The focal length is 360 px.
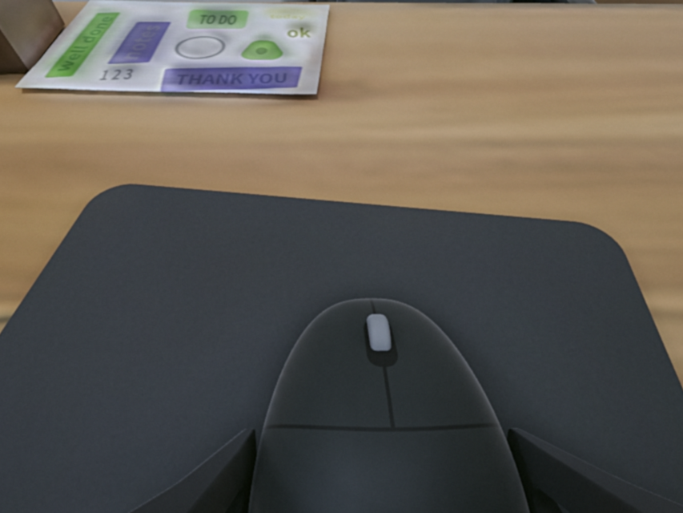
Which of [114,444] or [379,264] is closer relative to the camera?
[114,444]

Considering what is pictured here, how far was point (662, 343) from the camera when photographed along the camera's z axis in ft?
0.48

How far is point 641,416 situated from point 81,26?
16.26 inches

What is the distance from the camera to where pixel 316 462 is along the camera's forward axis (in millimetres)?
80

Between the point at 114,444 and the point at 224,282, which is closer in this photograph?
the point at 114,444

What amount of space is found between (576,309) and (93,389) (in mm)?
191

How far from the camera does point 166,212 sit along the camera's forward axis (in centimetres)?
17.8

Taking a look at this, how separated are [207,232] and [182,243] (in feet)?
0.04

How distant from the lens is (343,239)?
171 millimetres

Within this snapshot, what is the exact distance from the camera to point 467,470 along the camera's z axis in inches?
3.10

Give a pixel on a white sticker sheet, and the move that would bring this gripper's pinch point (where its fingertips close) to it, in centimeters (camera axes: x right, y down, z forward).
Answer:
(249, 65), offset (-7.6, -18.9, 14.6)

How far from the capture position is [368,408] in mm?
87

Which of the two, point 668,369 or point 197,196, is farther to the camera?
point 197,196

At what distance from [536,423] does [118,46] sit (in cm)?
34.0

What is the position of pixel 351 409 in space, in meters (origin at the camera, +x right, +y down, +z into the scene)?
(0.002, 0.037, 0.087)

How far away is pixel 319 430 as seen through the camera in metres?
0.09

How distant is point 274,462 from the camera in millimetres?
87

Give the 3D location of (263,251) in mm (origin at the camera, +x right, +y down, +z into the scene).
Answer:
(-36, -2, 166)
